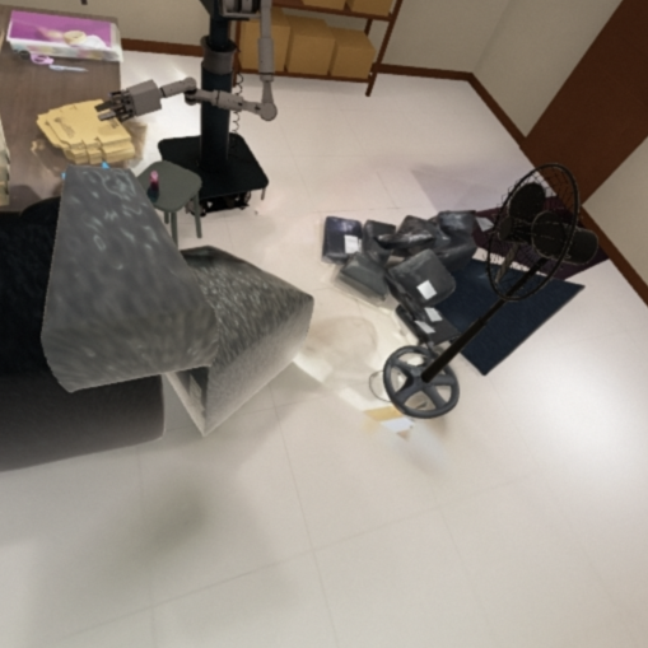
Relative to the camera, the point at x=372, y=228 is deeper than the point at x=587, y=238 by 4.1 feet.
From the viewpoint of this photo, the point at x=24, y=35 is 5.8 feet away.
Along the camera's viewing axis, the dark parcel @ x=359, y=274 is 7.9 feet out.
